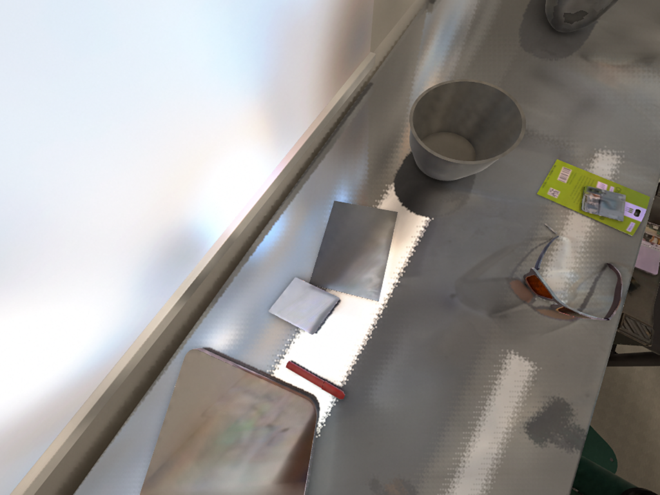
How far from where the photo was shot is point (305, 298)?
51.2 centimetres

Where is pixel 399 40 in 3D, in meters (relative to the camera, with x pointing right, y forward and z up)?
(0.225, 0.768, 0.672)

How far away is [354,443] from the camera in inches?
17.28

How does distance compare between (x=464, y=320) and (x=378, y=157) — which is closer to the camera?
(x=464, y=320)

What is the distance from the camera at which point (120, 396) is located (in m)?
0.527

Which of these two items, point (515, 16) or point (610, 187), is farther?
point (515, 16)

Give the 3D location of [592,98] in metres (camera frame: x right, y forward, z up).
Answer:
(0.684, 0.617, 0.387)

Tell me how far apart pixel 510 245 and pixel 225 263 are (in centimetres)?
67.2

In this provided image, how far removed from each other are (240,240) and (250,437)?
0.418m

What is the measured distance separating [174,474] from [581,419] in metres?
0.732

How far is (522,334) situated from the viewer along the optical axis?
1.524 feet

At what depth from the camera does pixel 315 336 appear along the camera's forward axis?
1.663 feet

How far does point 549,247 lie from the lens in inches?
20.12

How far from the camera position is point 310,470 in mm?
433

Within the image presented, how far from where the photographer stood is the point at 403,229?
561 mm

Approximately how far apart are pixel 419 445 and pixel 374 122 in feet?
2.466
